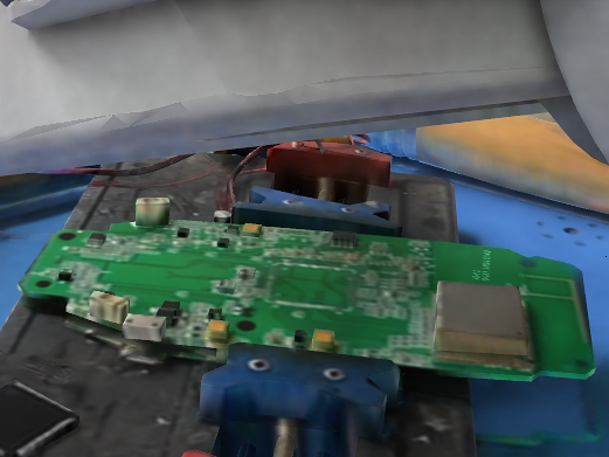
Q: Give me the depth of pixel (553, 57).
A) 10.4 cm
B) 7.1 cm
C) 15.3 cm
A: C
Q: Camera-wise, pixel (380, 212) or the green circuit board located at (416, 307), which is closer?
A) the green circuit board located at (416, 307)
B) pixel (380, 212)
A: A
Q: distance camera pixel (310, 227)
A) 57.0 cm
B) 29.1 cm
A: B
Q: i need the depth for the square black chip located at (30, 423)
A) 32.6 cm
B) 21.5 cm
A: B
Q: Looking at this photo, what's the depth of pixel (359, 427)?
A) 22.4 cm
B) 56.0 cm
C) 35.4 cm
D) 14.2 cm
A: A
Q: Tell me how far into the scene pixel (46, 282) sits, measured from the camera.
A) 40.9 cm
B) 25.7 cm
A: B
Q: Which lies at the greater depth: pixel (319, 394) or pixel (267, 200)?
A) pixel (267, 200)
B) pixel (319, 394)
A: A
